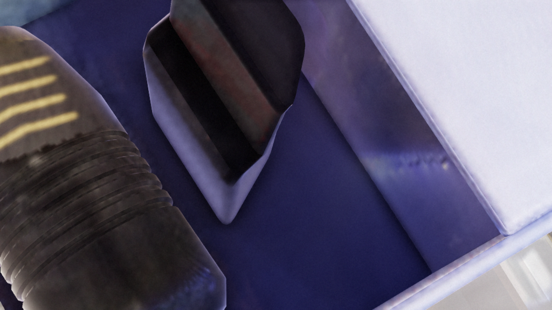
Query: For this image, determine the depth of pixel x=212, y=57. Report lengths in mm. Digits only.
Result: 190
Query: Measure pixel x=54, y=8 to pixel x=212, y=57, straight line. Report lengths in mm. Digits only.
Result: 95
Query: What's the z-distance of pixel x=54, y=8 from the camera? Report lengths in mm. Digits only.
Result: 262
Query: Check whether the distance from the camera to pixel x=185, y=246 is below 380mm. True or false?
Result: True
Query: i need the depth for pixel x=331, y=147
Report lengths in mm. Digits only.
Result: 258
